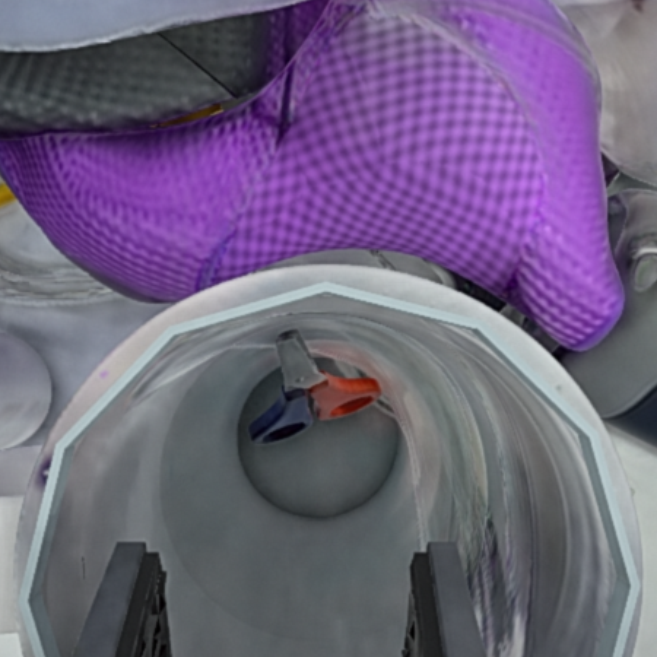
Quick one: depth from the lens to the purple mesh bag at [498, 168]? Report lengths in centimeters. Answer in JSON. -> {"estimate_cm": 26.6}
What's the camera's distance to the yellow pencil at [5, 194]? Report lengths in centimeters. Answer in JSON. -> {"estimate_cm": 37.7}
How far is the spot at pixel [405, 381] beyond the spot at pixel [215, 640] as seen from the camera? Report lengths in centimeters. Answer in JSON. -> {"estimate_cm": 9.5}
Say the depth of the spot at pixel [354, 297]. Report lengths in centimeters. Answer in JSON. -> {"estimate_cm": 13.3}
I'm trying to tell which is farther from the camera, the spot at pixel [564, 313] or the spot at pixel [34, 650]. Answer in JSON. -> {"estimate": "spot at pixel [564, 313]"}
